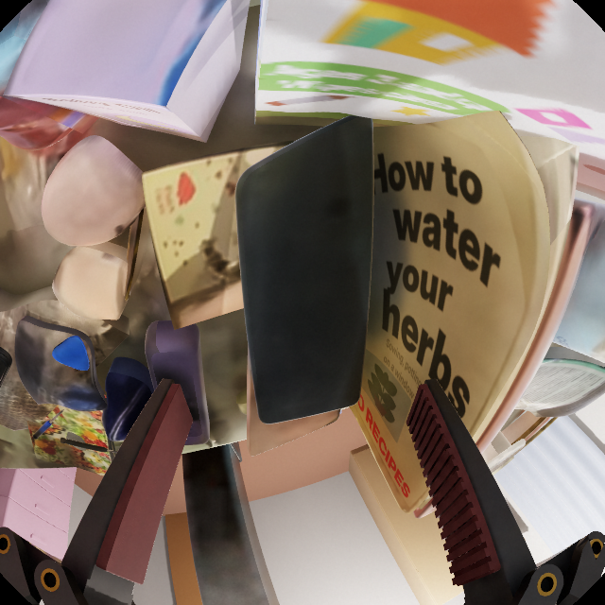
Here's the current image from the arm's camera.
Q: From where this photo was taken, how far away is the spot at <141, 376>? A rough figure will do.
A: 17 cm
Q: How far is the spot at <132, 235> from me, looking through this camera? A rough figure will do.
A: 12 cm
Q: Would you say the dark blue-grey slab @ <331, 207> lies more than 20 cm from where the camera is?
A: no
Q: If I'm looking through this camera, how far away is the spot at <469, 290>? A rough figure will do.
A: 10 cm
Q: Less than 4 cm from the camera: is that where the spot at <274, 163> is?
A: no
